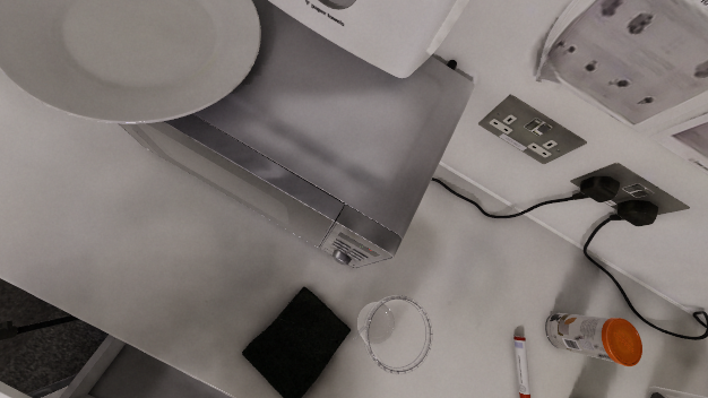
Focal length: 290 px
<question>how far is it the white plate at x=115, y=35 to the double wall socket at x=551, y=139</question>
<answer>60.1 cm</answer>
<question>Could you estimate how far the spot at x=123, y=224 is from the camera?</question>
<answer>50.7 cm</answer>
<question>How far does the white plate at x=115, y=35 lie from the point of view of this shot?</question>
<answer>31.6 cm</answer>
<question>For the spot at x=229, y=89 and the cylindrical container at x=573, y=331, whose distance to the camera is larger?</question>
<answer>the cylindrical container at x=573, y=331</answer>
